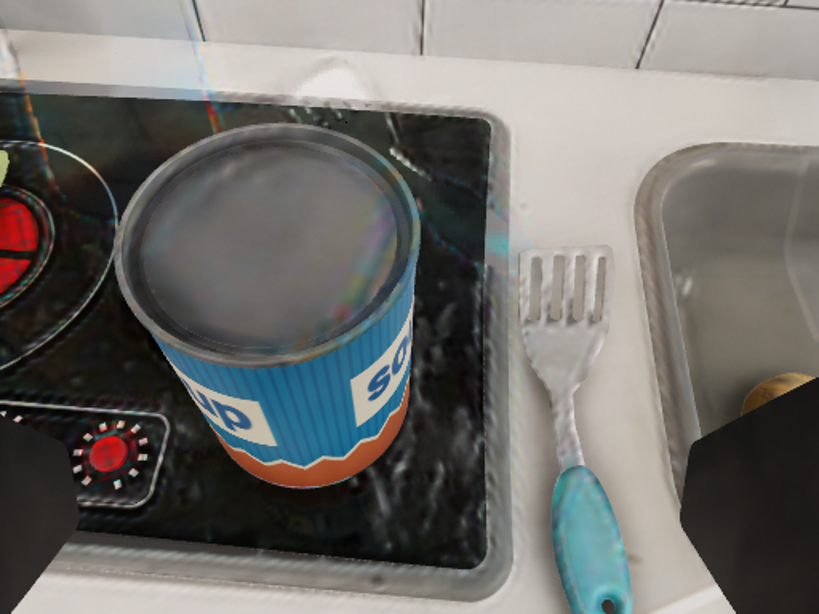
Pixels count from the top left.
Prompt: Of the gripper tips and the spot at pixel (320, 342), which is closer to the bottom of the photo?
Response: the gripper tips

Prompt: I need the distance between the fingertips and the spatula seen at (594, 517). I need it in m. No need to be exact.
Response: 0.12 metres

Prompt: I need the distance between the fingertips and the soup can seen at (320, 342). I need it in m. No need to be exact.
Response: 0.05 metres

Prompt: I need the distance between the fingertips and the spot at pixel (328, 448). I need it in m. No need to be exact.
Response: 0.09 metres

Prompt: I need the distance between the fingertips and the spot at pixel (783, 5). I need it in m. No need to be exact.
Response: 0.29 metres

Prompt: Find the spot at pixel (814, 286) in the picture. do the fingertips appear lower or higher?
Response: lower

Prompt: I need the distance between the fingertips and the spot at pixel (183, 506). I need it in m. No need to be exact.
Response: 0.13 metres

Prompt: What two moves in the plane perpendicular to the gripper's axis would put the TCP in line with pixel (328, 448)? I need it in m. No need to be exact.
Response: left 0.02 metres / down 0.04 metres

